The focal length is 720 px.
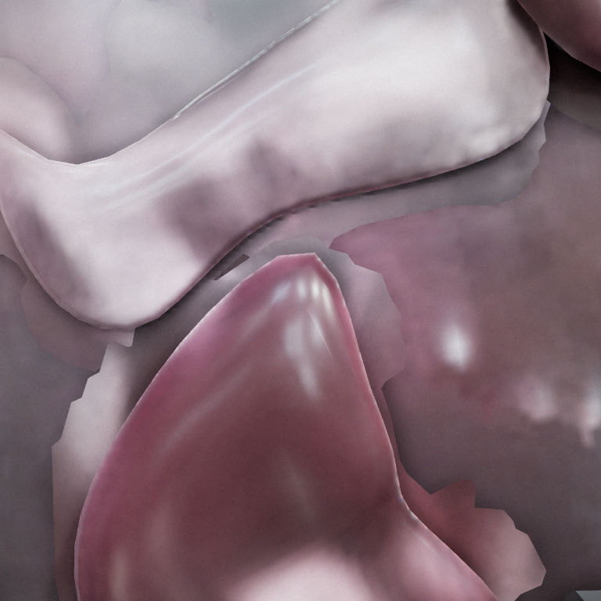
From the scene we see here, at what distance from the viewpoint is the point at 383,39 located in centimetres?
7.9

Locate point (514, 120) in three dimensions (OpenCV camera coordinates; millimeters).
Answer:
(24, -20, 82)

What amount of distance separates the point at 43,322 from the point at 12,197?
0.016m

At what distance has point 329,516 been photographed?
7.9 centimetres

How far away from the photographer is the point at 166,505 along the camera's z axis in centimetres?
7.9

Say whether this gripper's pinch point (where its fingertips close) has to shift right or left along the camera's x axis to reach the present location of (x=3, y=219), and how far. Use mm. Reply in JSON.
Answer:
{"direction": "left", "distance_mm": 31}

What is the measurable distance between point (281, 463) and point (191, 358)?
1.5cm

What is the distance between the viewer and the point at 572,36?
0.076 meters

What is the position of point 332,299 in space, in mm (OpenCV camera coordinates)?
(4, 0, 79)

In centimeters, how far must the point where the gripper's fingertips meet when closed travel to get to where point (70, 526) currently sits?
2.8

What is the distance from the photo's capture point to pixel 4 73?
8.5cm

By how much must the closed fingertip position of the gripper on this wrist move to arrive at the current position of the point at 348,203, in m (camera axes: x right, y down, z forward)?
(0.010, -0.052, 0.001)

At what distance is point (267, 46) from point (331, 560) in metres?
0.059

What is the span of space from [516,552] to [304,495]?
32mm

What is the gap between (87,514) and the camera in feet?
0.277

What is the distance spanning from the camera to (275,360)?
7.7cm

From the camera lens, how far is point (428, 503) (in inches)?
3.60

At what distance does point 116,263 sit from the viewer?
8.1cm

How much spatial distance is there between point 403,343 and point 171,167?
0.114ft

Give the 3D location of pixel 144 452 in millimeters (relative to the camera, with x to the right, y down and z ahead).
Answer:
(-17, 17, 80)
